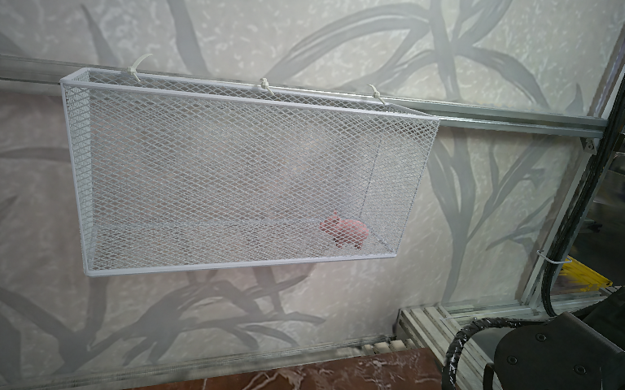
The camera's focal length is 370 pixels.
quick q: the spot at pixel 555,229 farther from cam than the white mesh basket at 88,192? True or false?
True.
Verify: the spot at pixel 73,82 has smaller depth from the camera than the spot at pixel 251,85. True or false?
True.
Estimate the distance from the camera to the spot at pixel 543,312. Report lengths in centimeters.
About 73.4 cm.
If you measured from the camera, would the spot at pixel 601,296 or the spot at pixel 255,92 be closer?
The spot at pixel 255,92.
distance from camera to the spot at pixel 175,81? Report lengths in centimeters.
About 37.1 cm.
